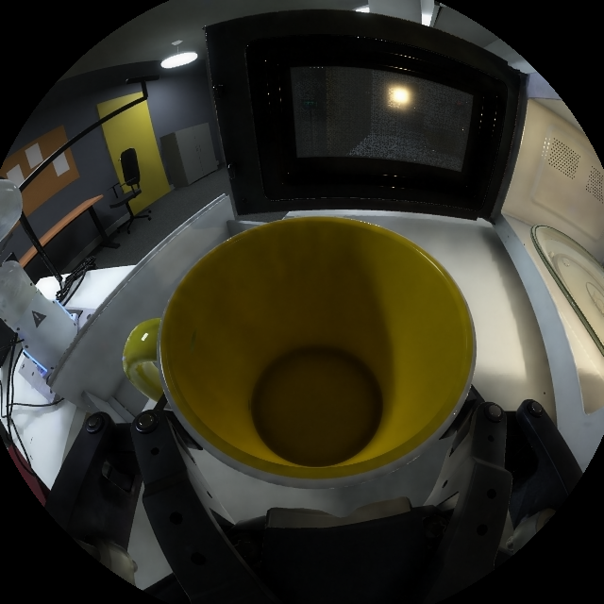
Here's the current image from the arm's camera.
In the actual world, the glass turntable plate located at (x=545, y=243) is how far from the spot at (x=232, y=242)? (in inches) Looks like 12.7 inches.
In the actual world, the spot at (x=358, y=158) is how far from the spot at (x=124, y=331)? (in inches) Looks like 18.4 inches.
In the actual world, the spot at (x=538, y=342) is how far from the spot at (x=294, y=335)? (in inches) Looks like 9.0 inches.
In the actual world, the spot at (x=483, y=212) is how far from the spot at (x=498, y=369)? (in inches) Looks like 9.1 inches.
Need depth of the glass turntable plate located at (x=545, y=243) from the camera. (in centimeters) About 15.0 centimeters from the camera.
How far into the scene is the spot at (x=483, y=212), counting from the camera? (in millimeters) Roughly 230 millimeters from the viewpoint.
